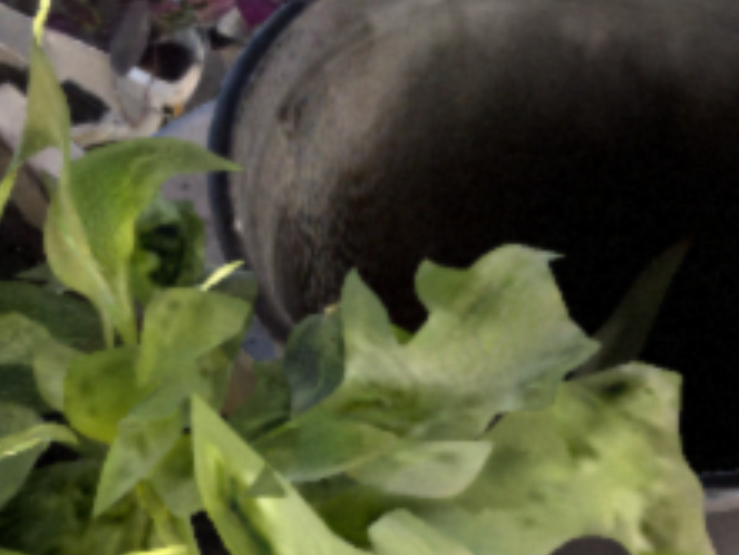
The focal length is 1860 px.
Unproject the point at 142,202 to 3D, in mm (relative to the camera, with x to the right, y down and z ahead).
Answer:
(-28, -9, 238)

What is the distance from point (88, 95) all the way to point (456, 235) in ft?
3.042

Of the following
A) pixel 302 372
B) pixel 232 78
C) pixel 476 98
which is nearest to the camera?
pixel 302 372

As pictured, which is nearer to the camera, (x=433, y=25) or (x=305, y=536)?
(x=305, y=536)

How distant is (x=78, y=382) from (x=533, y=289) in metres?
0.068

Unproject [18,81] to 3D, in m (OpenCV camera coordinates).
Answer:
(-0.244, -0.137, 1.338)

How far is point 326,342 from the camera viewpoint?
268 millimetres

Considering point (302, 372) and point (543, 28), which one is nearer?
point (302, 372)

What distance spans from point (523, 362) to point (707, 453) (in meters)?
0.190

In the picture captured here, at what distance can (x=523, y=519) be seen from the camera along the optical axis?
248mm

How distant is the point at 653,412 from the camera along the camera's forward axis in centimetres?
27.0

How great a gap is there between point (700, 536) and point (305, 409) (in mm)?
57

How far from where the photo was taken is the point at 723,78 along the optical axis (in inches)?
15.28

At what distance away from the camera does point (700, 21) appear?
384mm

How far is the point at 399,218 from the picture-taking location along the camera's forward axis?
0.412 metres

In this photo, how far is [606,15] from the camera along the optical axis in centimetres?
38.8

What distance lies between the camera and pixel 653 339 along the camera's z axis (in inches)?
17.15

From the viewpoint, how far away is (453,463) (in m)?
0.225

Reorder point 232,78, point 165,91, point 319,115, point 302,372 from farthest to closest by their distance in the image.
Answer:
point 165,91, point 319,115, point 232,78, point 302,372

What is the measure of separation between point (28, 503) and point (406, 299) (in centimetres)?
19.2

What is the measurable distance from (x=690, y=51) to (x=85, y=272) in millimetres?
189

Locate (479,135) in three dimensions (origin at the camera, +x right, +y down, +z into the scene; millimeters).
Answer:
(24, -31, 406)

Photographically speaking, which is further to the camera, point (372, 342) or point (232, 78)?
point (232, 78)
